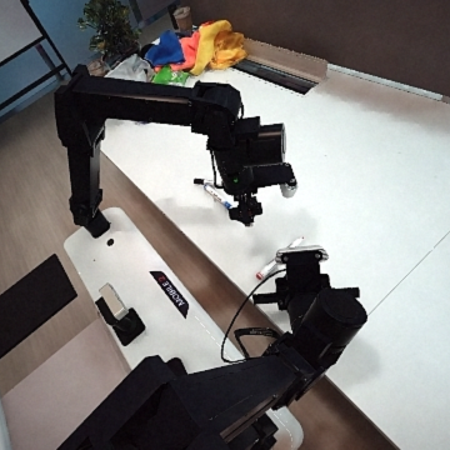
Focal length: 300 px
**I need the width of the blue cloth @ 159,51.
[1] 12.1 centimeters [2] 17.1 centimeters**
[1] 12.1 centimeters

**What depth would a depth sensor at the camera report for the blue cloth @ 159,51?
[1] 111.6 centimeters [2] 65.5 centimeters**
[1] 111.6 centimeters

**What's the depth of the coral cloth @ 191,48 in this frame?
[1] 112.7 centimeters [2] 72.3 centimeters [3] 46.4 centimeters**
[1] 112.7 centimeters

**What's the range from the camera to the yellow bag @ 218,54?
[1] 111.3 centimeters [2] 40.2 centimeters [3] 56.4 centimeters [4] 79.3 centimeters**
[1] 111.3 centimeters

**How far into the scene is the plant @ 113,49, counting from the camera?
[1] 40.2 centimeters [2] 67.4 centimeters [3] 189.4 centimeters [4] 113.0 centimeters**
[4] 113.0 centimeters

